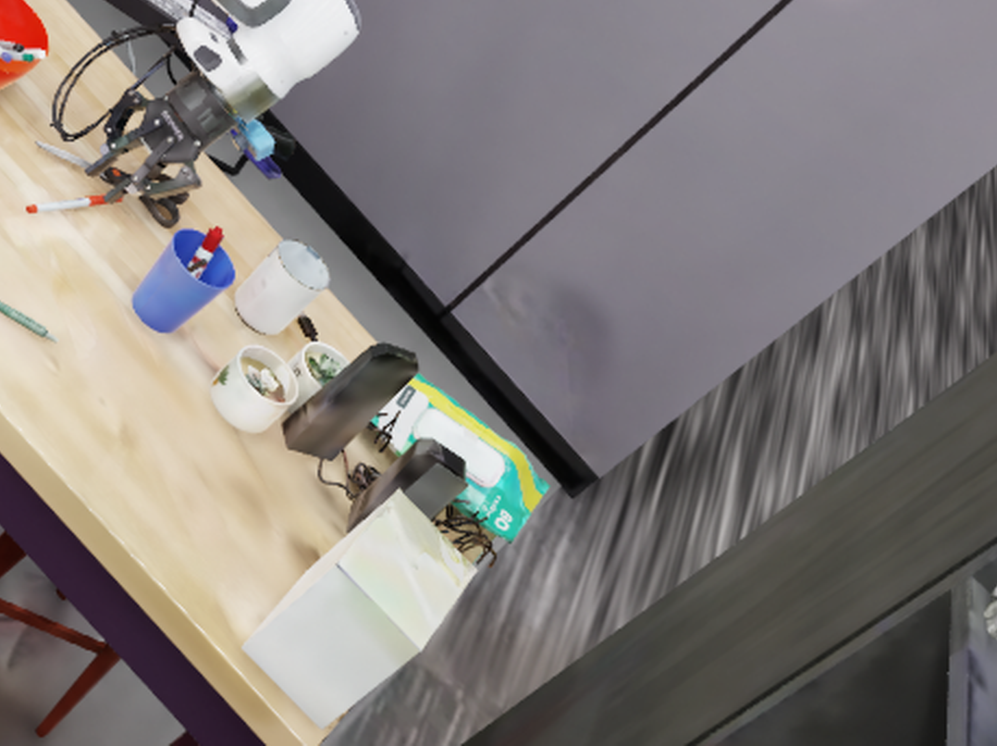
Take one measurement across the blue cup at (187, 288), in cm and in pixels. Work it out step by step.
Real span ≈ 7.3 cm
Opposite edges: (153, 263), (208, 304)
Span in the image = sqrt((208 - 153)^2 + (304 - 263)^2) = 69 px
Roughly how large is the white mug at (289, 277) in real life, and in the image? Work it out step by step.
Real span ≈ 11.6 cm
Opposite edges: (244, 323), (315, 252)
Span in the image = sqrt((315 - 244)^2 + (323 - 252)^2) = 100 px
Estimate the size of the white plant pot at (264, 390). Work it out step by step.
Real span ≈ 7.9 cm
Opposite edges: (227, 363), (279, 415)
Span in the image = sqrt((279 - 227)^2 + (415 - 363)^2) = 74 px
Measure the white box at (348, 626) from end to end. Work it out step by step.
Real span ≈ 21.7 cm
Opposite edges: (283, 690), (442, 535)
Span in the image = sqrt((442 - 283)^2 + (690 - 535)^2) = 222 px
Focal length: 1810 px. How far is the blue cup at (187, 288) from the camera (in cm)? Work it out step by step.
Distance from the camera = focal length * real span / span in the image = 1810 * 7.3 / 69 = 191.5 cm
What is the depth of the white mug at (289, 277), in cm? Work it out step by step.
Distance from the camera = focal length * real span / span in the image = 1810 * 11.6 / 100 = 210.0 cm
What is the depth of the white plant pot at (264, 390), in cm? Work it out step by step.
Distance from the camera = focal length * real span / span in the image = 1810 * 7.9 / 74 = 193.2 cm
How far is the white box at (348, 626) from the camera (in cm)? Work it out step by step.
Distance from the camera = focal length * real span / span in the image = 1810 * 21.7 / 222 = 176.9 cm
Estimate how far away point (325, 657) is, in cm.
171.4
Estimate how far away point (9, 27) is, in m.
2.04
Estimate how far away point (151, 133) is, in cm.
200.3
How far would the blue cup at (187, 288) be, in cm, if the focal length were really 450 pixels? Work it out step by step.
Distance from the camera = focal length * real span / span in the image = 450 * 7.3 / 69 = 47.6 cm
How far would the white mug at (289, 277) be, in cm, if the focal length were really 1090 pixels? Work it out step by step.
Distance from the camera = focal length * real span / span in the image = 1090 * 11.6 / 100 = 126.4 cm
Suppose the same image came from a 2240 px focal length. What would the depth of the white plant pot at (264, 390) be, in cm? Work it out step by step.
Distance from the camera = focal length * real span / span in the image = 2240 * 7.9 / 74 = 239.1 cm
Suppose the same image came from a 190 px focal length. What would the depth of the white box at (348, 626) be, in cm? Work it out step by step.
Distance from the camera = focal length * real span / span in the image = 190 * 21.7 / 222 = 18.6 cm
